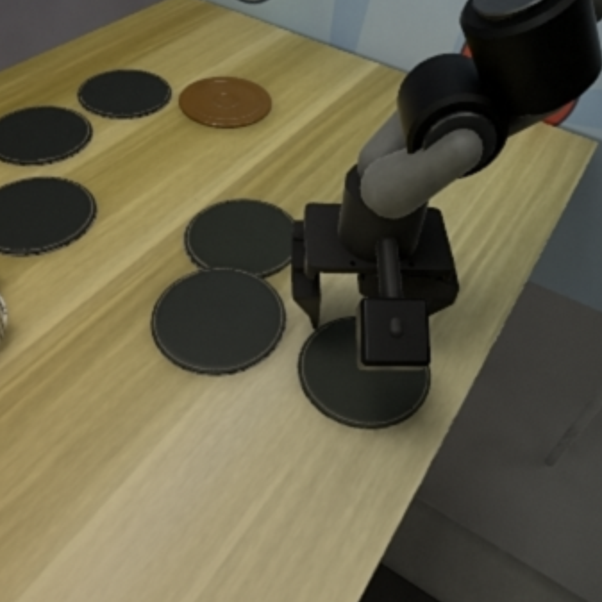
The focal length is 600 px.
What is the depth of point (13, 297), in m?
0.482
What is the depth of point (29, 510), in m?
0.373
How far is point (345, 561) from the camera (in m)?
0.371
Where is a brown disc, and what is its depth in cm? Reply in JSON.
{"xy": [233, 102], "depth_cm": 70.1}
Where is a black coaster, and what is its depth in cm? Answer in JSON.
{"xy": [190, 322], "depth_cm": 47.6}
